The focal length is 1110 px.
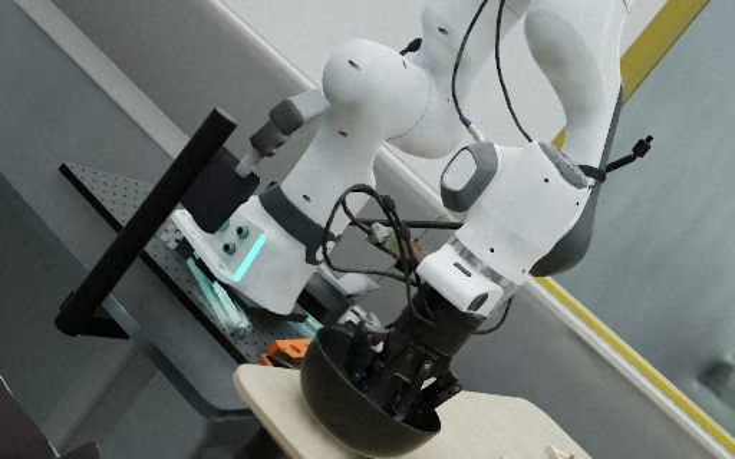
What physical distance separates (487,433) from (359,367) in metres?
0.462

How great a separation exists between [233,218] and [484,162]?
50.7cm

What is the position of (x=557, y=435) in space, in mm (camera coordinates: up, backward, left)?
(-338, -1824, -312)

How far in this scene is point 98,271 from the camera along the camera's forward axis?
1.310m

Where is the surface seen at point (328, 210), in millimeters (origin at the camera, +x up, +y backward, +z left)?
(26, -1518, 54)

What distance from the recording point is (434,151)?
5.131 ft

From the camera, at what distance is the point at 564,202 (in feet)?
3.612

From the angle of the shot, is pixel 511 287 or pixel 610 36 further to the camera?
pixel 610 36

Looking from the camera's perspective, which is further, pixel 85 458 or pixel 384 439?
pixel 384 439

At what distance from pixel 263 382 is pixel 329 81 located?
461mm

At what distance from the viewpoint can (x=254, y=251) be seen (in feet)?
4.973

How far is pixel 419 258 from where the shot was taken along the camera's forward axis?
1190 mm

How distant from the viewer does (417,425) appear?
1.232 meters

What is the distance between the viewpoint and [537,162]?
110.3cm

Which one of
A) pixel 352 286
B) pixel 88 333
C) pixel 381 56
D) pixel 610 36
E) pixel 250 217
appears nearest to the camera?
pixel 610 36

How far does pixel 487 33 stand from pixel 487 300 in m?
0.483

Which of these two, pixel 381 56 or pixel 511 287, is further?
pixel 381 56

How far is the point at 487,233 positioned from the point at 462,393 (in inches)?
23.07

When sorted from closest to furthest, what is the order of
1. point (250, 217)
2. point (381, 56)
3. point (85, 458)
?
point (85, 458), point (381, 56), point (250, 217)

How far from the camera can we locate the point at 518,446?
1.607m

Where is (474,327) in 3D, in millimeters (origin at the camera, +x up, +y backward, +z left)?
(-101, -1143, -110)

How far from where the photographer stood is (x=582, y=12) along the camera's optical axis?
4.033 ft

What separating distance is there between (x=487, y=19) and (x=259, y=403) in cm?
62.6
